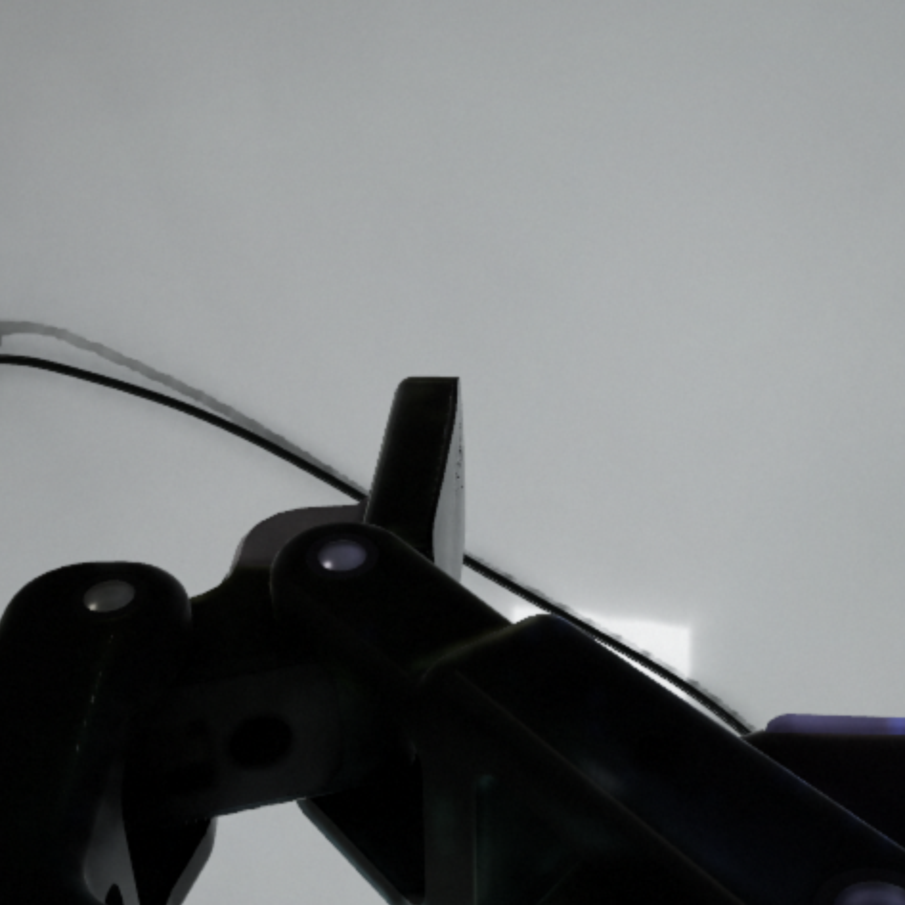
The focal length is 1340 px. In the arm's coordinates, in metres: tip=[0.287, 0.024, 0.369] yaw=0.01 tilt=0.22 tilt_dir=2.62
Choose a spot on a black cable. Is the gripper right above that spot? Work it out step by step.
Black cable: at (196, 410)
Spot straight below the gripper: (835, 114)
Offset right in the picture ≈ -0.231 m
Offset up in the picture ≈ -0.120 m
Picture right, in the arm's axes = (cos(yaw), sin(yaw)) = (cos(0.01), sin(0.01)) = (1.000, 0.010)
Picture up, in the arm's axes = (-sin(yaw), cos(yaw)) = (-0.010, 1.000)
Move = offset right × picture right + offset up × picture up = -0.231 × (1.000, 0.010) + (-0.120) × (-0.010, 1.000) = (-0.230, -0.122) m
Target = tip + move = (0.287, 0.024) + (-0.230, -0.122) = (0.057, -0.098) m
Distance to move = √((-0.230)² + (-0.122)²) = 0.260 m
Lined up (within 0.02 m)? 0.260 ≥ 0.02, so no
